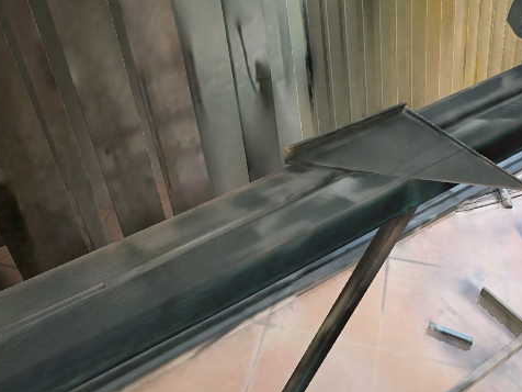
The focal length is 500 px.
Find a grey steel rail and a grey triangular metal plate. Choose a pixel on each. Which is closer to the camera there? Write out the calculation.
Grey steel rail: pixel (44, 314), depth ≈ 27.9 cm
Grey triangular metal plate: pixel (396, 137), depth ≈ 38.0 cm
Comparison: 27.9 < 38.0
Answer: grey steel rail
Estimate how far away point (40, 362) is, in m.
0.254
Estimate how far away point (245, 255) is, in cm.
29.9
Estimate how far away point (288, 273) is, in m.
0.323
